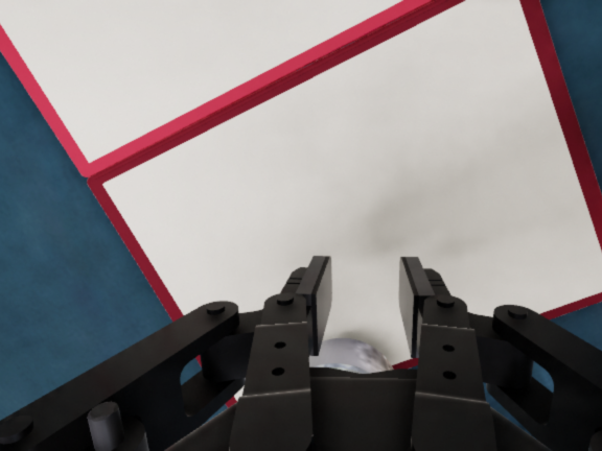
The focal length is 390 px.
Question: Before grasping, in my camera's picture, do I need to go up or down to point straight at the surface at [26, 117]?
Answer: In the camera picture, the vertical way to aim at the surface at [26, 117] is up.

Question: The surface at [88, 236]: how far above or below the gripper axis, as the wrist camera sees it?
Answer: In the gripper's frame, the surface at [88, 236]'s up/down displacement from the approach line is 0.3 cm up.

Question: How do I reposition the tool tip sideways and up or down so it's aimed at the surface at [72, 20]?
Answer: The in-plane displacement between the gripper axis and the surface at [72, 20] amounts to 12.9 cm left and 10.3 cm up.

